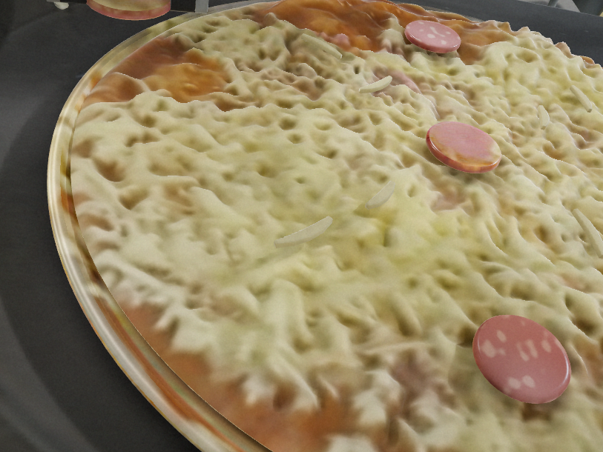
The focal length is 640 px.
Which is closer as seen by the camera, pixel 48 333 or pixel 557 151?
pixel 48 333

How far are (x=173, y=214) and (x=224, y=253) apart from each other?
27 mm

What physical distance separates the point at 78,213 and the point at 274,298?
2.98 inches

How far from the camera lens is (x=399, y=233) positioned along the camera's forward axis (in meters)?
0.24

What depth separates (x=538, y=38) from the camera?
0.38m

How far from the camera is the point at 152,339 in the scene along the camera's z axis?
189mm

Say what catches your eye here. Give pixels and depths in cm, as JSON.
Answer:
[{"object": "cheese shred", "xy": [592, 236], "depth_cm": 24.9}]

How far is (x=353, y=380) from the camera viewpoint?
0.19 metres

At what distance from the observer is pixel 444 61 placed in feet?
1.15

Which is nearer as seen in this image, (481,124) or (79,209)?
(79,209)

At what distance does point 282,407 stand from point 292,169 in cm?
10.9

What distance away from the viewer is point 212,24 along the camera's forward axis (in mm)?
338

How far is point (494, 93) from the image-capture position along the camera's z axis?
0.34 m

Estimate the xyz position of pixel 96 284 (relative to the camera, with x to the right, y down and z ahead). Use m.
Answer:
(-0.065, 0.019, 0.205)

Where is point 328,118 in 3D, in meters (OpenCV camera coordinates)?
(0.013, -0.049, 0.290)

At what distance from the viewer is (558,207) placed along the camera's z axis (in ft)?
0.88

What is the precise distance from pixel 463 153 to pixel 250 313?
5.00 inches

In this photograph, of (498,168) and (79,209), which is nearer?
(79,209)
